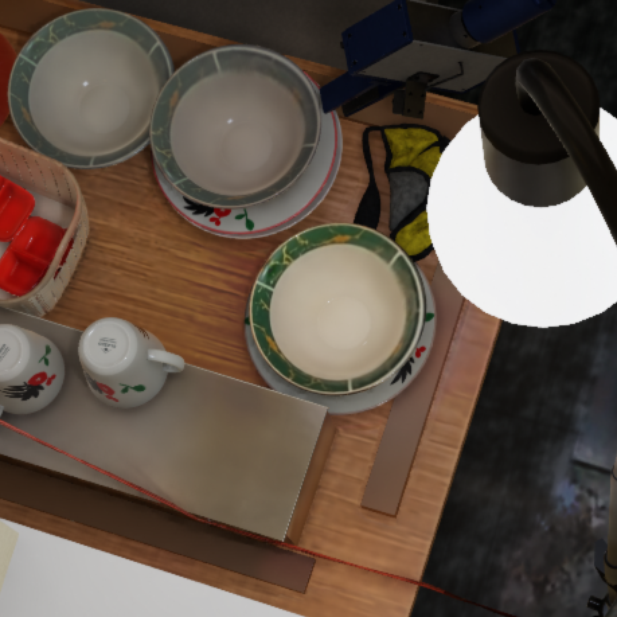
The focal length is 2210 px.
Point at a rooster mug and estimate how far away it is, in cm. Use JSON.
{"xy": [113, 350], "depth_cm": 208.7}
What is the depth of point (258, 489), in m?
2.130
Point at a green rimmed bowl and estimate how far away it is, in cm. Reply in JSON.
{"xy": [343, 312], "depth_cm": 224.6}
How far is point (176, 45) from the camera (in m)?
2.346
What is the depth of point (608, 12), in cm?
305.4
